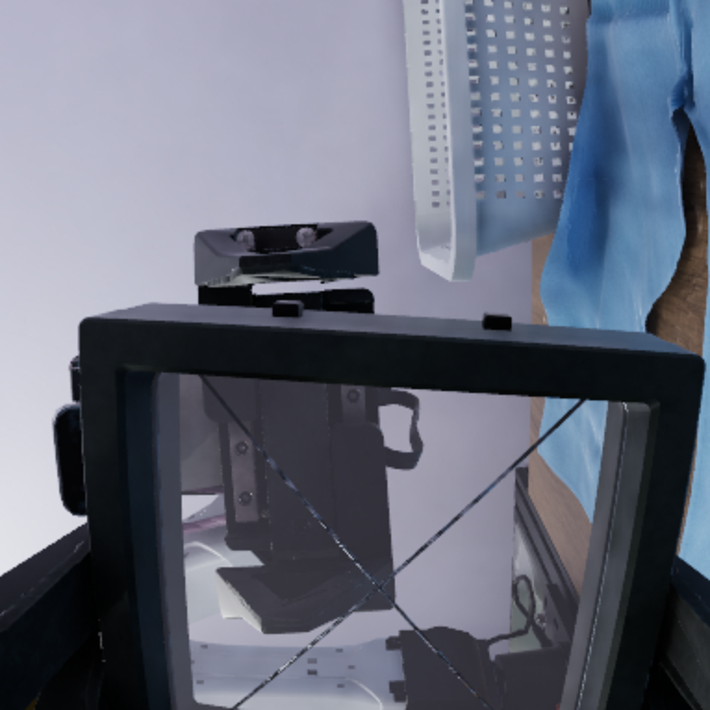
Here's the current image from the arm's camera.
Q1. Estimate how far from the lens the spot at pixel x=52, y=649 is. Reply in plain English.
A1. Roughly 0.072 metres.

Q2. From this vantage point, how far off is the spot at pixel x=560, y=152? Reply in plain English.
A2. The camera is 0.443 metres from the spot at pixel x=560, y=152.

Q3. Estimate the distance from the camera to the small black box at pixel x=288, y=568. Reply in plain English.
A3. It's 0.090 metres away.

